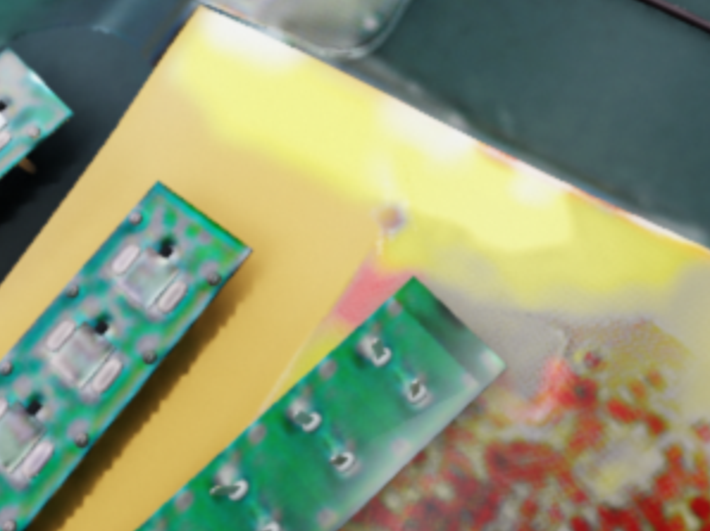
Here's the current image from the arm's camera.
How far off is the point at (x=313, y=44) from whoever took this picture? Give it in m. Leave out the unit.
0.237
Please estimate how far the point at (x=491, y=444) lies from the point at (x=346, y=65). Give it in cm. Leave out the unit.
14.7
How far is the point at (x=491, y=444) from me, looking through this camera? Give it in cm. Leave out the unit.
18.7
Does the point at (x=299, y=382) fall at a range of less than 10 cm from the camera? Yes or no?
no
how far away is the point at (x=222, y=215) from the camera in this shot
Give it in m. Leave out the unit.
0.218
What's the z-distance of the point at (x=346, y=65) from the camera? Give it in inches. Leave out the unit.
9.3
